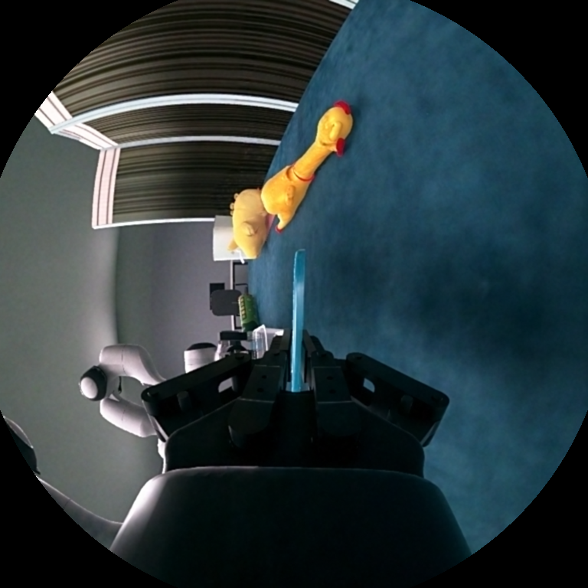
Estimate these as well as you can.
A straight line from the yellow plush toy near (251, 201) to the teal lid near (298, 318) would be 0.531 metres long.
Between the point at (401, 462) and the yellow rubber chicken near (278, 191), the distance is 0.354 metres.
The direct distance between the point at (103, 385) and the point at (311, 166) works out to 0.789 metres.
Relative to the camera, the yellow rubber chicken near (278, 191) sits at a depth of 0.322 metres.
The 3D distance between the point at (210, 94) and the point at (253, 356) comes to 0.910 metres.
